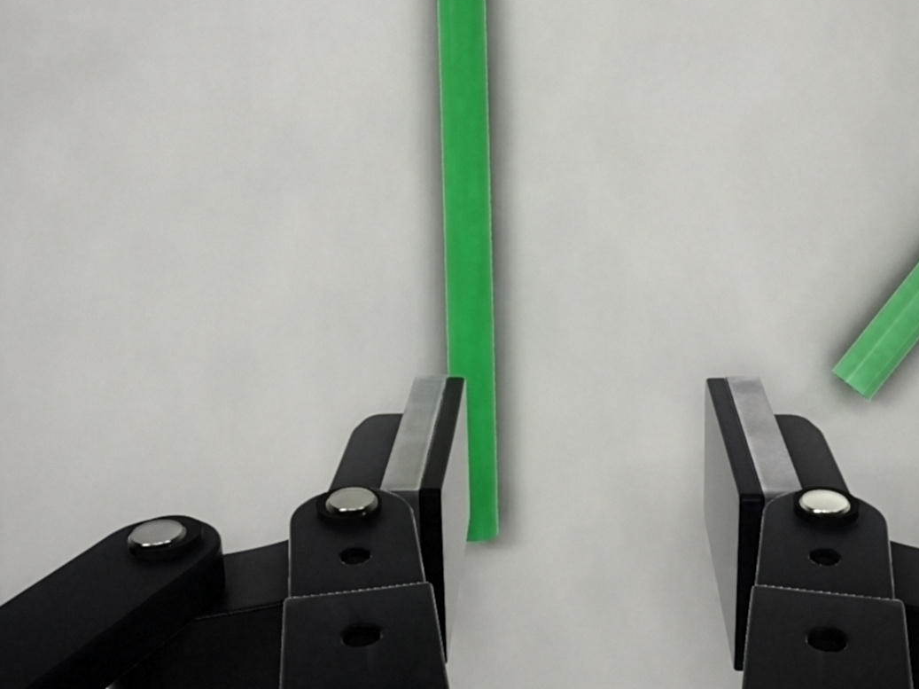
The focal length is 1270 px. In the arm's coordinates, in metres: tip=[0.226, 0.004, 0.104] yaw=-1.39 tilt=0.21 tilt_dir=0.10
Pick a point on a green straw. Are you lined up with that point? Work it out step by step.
Green straw: at (471, 105)
Going straight down, the gripper lands at: (574, 392)
Offset right in the picture: about -0.017 m
Offset up in the picture: about 0.049 m
Picture right, in the arm's axes = (cos(yaw), sin(yaw)) = (cos(-1.39), sin(-1.39)) = (0.180, -0.984)
Picture up, in the arm's axes = (-sin(yaw), cos(yaw)) = (0.984, 0.180)
Move = offset right * picture right + offset up * picture up = -0.017 * (0.180, -0.984) + 0.049 * (0.984, 0.180) = (0.045, 0.026) m
Goal = tip + move = (0.226, 0.004) + (0.045, 0.026) = (0.271, 0.030) m
Distance to move = sqrt(0.045^2 + 0.026^2) = 0.052 m
Lined up (within 0.02 m)? 0.052 >= 0.02, so no
